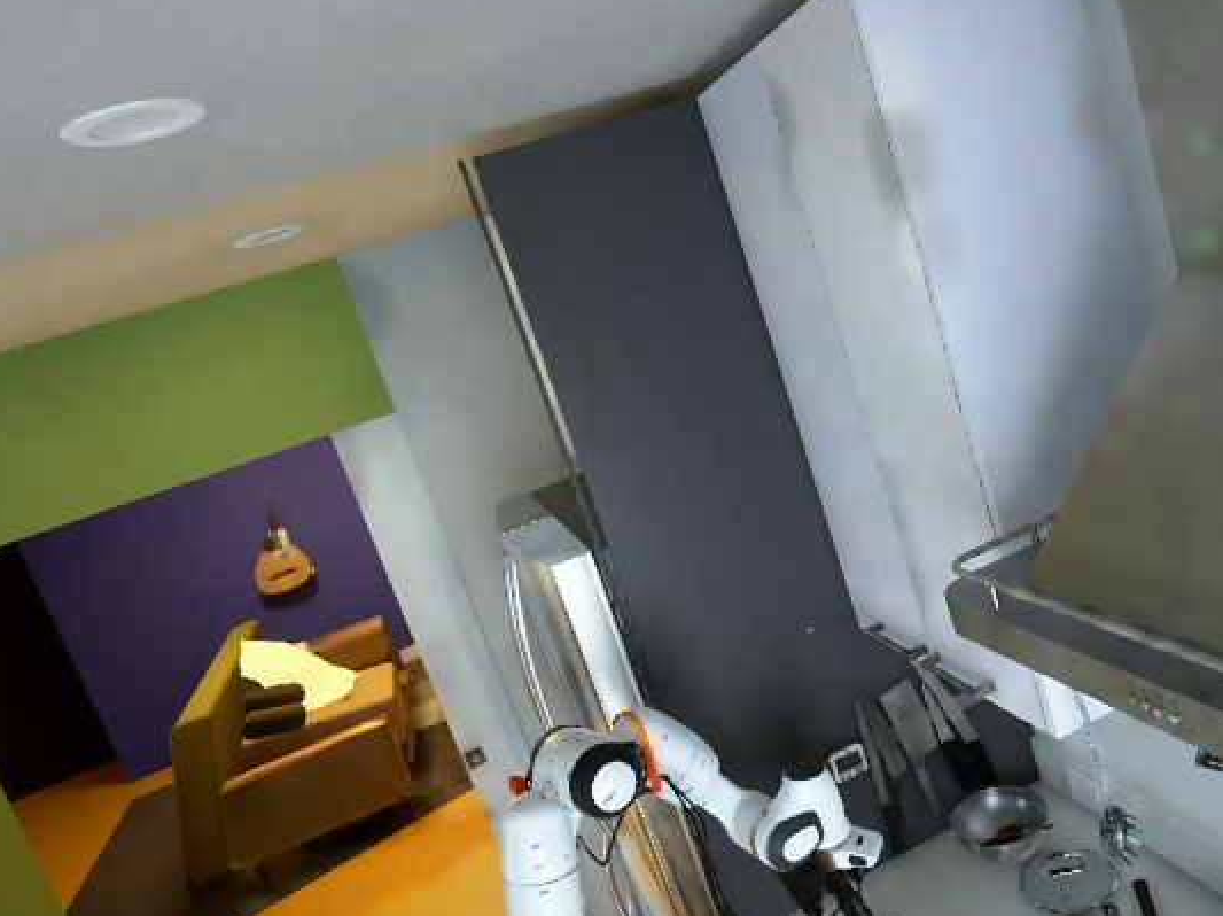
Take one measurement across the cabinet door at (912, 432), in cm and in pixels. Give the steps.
Actual size ≈ 106.3 cm
Edge pixels: (798, 11), (984, 697)
Size in the image = sqrt((984 - 798)^2 + (697 - 11)^2) = 711 px
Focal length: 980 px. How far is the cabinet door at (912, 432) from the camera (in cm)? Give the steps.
Distance from the camera = focal length * actual size / size in the image = 980 * 106.3 / 711 = 146.5 cm
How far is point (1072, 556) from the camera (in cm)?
110.0
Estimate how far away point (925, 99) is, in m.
1.235
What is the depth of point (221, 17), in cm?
88.4
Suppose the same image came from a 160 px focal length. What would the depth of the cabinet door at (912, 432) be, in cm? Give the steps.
Distance from the camera = focal length * actual size / size in the image = 160 * 106.3 / 711 = 23.9 cm
